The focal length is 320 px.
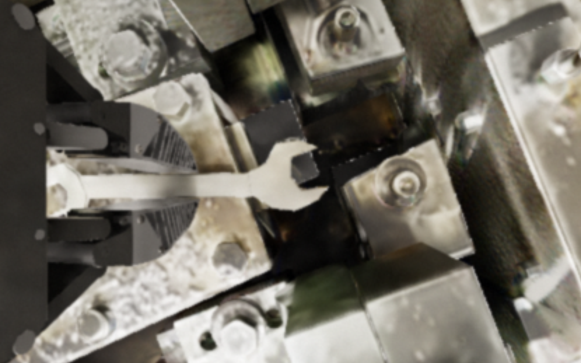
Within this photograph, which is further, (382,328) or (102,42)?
(102,42)

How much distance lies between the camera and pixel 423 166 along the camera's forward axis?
206 mm

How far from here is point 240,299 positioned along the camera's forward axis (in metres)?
0.204

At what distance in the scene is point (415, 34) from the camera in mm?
202

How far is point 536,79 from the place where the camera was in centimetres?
14.2

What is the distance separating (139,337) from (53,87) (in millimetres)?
287

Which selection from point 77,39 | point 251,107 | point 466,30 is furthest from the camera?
point 251,107

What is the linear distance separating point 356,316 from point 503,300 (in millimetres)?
141

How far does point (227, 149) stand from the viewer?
0.638ft

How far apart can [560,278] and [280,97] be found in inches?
9.49

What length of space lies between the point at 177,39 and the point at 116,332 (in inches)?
7.80

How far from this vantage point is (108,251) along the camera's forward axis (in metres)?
0.109

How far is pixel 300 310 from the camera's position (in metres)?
0.145

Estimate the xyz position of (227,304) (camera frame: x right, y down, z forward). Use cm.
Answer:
(-4.2, 8.1, 20.4)

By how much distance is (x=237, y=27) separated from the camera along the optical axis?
20.3cm

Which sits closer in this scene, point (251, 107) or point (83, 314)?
point (83, 314)

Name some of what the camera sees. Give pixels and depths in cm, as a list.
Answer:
- open-end wrench (286, 194): 17.6 cm

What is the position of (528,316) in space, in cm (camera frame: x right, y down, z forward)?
(14.3, 8.1, 19.0)
